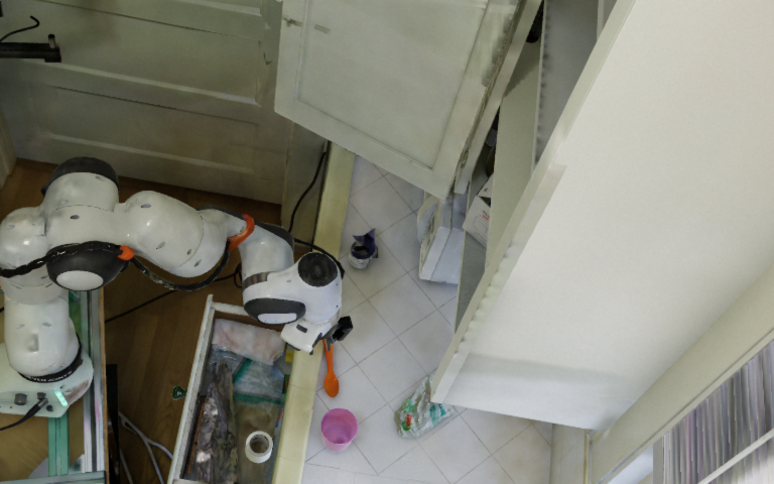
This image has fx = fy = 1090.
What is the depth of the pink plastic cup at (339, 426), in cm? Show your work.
Actual size: about 8.2 cm
Edges: (323, 443), (352, 414)
Size in pixels = sqrt((352 - 323)^2 + (443 - 414)^2) = 41 px
Distance from the camera = focal length * actual size / size in pixels = 1090 * 8.2 / 41 = 218.0 cm
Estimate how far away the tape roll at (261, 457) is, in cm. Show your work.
Actual size: about 6.8 cm
Edges: (259, 431), (259, 462)
Size in pixels = 462 - 431 = 31 px
Distance from the camera = focal length * actual size / size in pixels = 1090 * 6.8 / 31 = 239.1 cm
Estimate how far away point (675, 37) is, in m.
1.037
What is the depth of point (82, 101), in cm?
313.1
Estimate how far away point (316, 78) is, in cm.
203.8
